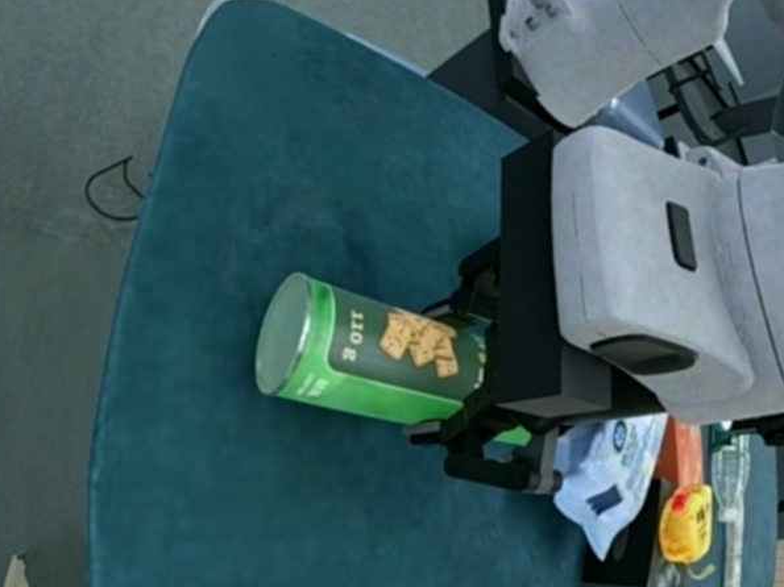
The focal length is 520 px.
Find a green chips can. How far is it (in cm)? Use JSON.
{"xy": [306, 363], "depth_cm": 23.6}
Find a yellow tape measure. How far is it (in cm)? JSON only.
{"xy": [679, 527], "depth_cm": 39.7}
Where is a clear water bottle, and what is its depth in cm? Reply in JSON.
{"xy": [725, 452], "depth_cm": 68.0}
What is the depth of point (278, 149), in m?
0.34
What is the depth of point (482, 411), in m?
0.24
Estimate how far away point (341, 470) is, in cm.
31.6
